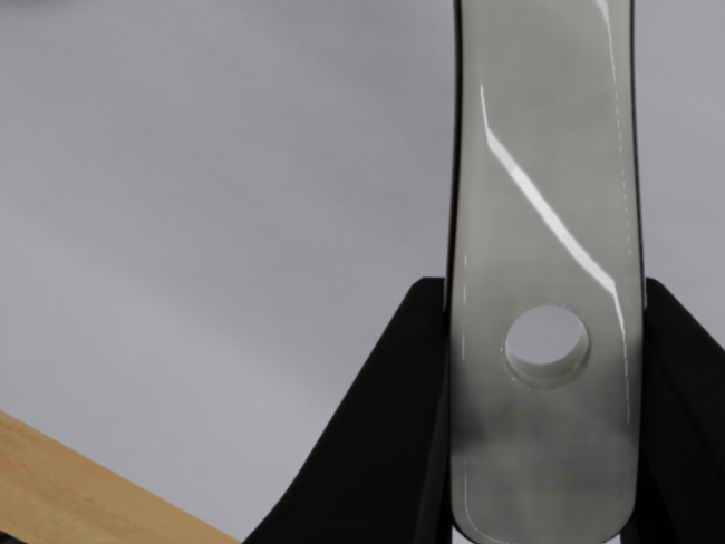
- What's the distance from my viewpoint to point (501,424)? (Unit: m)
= 0.071
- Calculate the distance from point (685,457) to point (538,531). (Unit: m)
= 0.020
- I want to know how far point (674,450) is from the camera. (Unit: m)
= 0.061
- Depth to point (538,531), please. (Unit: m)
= 0.075
